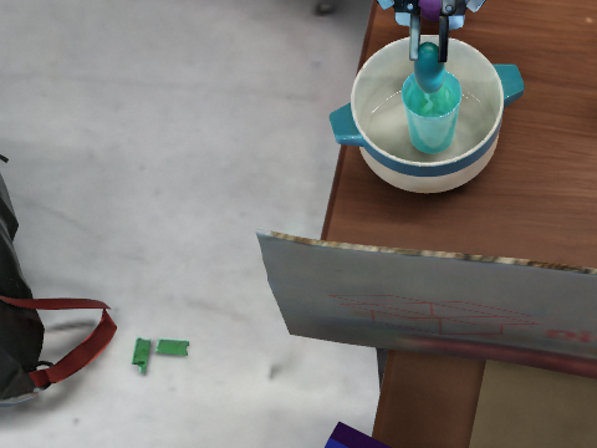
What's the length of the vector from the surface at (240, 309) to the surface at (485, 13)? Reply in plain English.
approx 0.82 meters
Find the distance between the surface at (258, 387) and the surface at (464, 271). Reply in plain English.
Straight line: 0.97 meters.
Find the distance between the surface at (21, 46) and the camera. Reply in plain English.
Its depth is about 2.39 meters.
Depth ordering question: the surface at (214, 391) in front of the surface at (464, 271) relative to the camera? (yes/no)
no
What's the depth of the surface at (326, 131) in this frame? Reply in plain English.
The surface at (326, 131) sits about 2.29 meters away.
